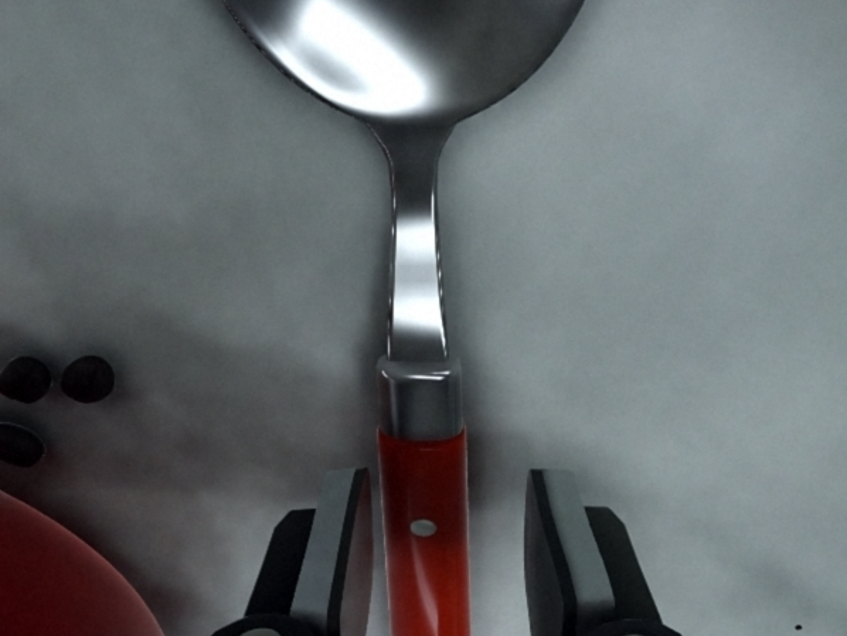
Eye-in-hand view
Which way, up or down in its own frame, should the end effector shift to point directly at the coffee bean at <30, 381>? up
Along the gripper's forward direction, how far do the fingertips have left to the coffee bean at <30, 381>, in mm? ~6 millimeters
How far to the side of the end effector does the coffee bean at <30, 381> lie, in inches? left by 3 inches
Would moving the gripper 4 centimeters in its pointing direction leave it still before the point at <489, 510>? no
